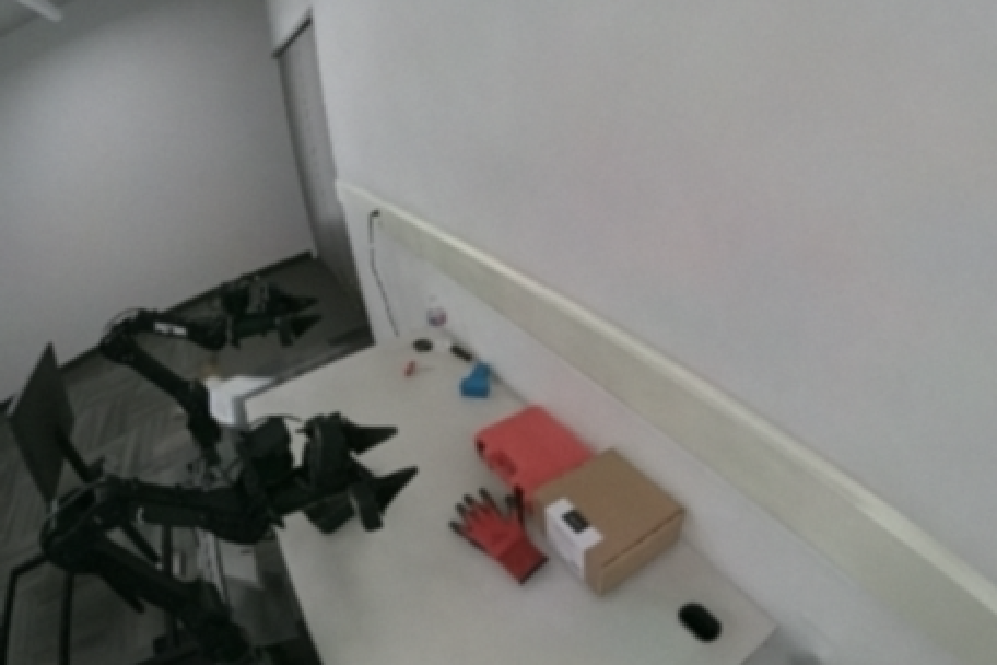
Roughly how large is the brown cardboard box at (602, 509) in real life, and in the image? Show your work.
Physical size: about 26.2 cm
Edges: (569, 470), (649, 563)
Size in pixels = sqrt((649 - 569)^2 + (563 - 470)^2) = 123 px
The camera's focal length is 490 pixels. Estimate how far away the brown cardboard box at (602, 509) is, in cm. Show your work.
Depth = focal length * physical size / size in pixels = 490 * 26.2 / 123 = 104.4 cm
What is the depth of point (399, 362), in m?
1.615
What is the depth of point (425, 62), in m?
1.088
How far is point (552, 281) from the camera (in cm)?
104.9
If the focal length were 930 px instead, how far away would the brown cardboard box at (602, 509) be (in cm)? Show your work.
Depth = focal length * physical size / size in pixels = 930 * 26.2 / 123 = 198.1 cm
